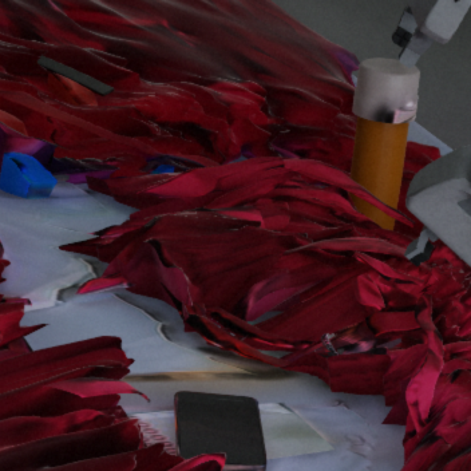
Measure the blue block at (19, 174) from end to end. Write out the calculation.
Real size ≈ 6.5 cm
Edge pixels: (1, 168), (54, 186)
Size in the image = √((54 - 1)² + (186 - 168)²) = 56 px
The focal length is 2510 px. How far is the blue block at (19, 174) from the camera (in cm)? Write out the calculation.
Distance = focal length × real size / size in the image = 2510 × 6.5 / 56 = 291.3 cm
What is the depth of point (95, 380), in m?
2.184
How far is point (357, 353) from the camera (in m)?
2.383
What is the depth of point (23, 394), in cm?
216.7
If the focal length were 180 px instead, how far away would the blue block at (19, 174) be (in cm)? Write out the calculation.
Distance = focal length × real size / size in the image = 180 × 6.5 / 56 = 20.9 cm
